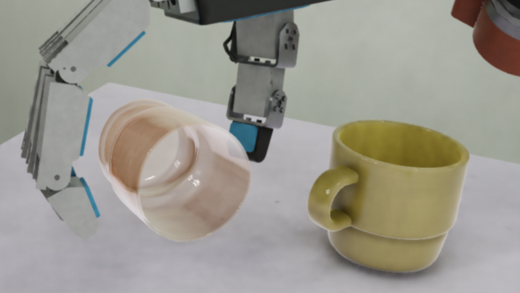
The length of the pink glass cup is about 11.0 centimetres.
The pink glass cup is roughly 7.3 centimetres across.
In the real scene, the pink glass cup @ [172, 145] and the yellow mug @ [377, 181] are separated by 17.1 centimetres, point to point.
